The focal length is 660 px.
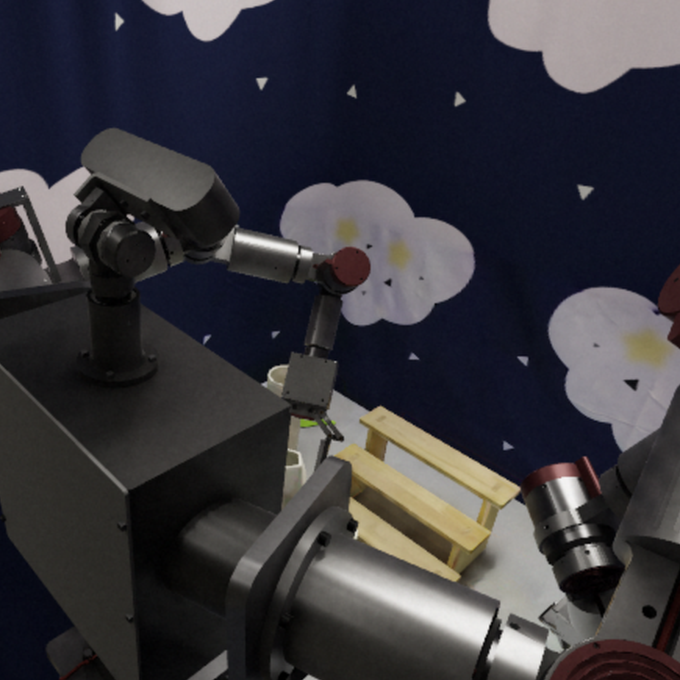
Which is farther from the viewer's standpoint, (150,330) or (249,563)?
(150,330)

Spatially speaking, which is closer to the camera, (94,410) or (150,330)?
(94,410)

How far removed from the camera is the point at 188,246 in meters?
1.005

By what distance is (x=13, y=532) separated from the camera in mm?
689

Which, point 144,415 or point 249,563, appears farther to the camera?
point 144,415

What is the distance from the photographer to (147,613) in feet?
1.679

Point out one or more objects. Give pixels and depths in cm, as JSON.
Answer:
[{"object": "light wooden tiered shelf", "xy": [380, 429], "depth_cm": 127.9}]

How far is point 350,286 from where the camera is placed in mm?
1097

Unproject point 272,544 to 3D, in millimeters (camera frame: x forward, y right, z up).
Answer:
(435, -47, -137)

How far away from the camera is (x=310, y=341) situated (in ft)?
3.762

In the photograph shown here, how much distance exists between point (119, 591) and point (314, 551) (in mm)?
169

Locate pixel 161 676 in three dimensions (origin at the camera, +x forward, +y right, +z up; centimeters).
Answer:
(56.9, -16.1, -30.1)

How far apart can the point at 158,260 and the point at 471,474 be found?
0.654 m

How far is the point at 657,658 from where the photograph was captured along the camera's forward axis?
392 mm

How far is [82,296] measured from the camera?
65.6 cm

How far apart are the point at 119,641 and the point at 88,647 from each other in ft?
0.861

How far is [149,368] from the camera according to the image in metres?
0.549

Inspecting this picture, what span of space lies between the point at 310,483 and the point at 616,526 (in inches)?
12.40
